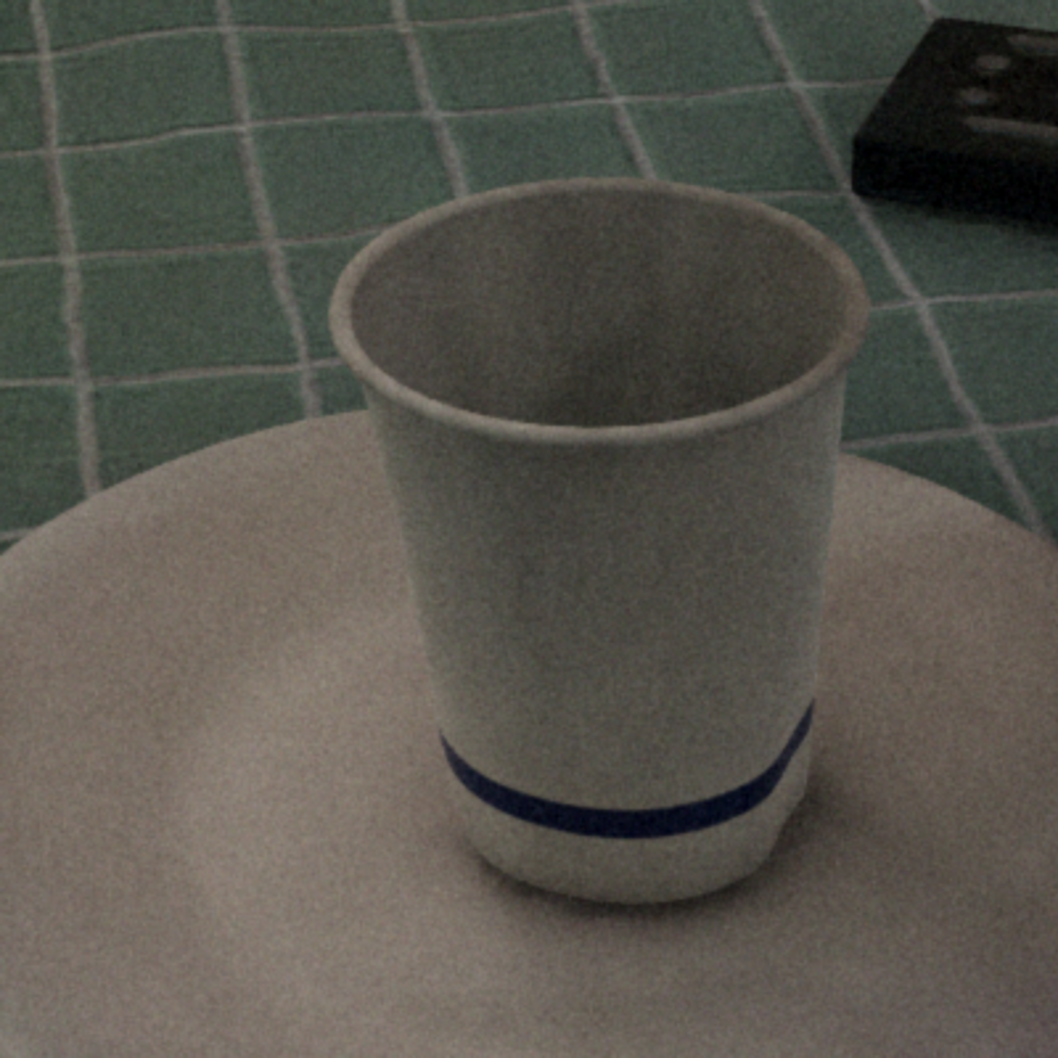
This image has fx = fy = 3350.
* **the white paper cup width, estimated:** 2 inches.
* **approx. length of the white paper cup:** 4 inches.
